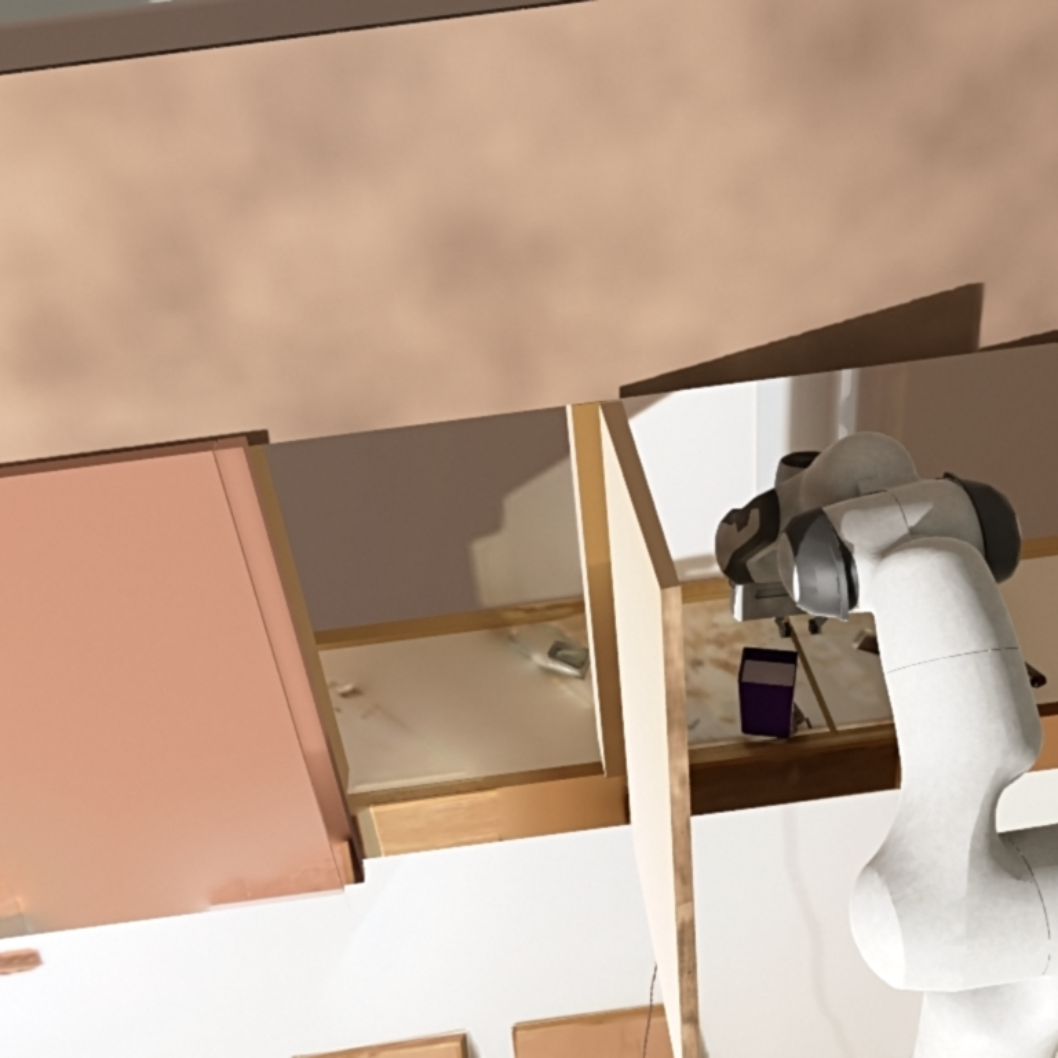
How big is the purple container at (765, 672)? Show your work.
Real span ≈ 11.8 cm
Opposite edges: (761, 735), (769, 648)
Span in the image = √((769 − 761)² + (735 − 648)²) = 87 px
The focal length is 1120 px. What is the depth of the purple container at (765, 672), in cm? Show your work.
Distance = focal length × real span / span in the image = 1120 × 11.8 / 87 = 151.9 cm
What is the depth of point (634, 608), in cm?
109.4
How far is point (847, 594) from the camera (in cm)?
100.8
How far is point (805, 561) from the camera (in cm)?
101.5
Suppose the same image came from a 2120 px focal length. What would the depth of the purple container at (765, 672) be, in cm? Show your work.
Distance = focal length × real span / span in the image = 2120 × 11.8 / 87 = 287.5 cm
